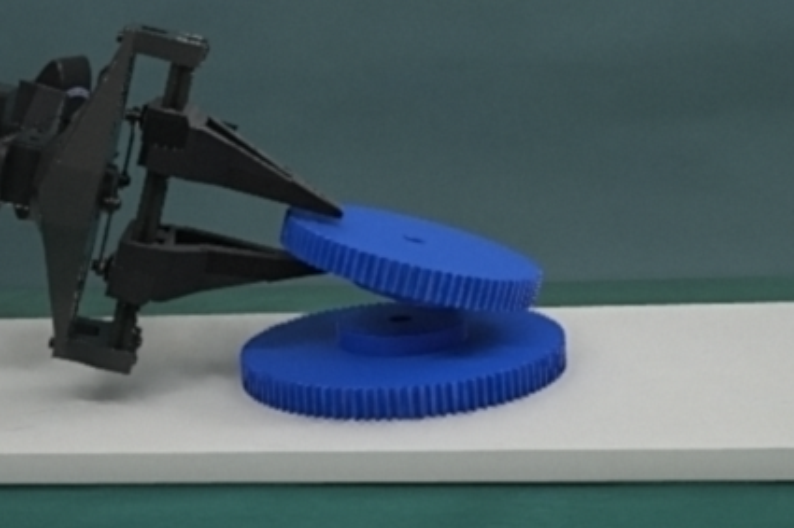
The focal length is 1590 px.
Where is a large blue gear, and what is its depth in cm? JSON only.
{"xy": [357, 379], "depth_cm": 67.7}
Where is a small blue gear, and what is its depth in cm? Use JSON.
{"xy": [352, 249], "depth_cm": 67.7}
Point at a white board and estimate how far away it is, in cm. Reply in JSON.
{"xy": [185, 398], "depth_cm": 71.4}
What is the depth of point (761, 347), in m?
0.737
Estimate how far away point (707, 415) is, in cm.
64.7
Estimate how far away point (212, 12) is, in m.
1.000
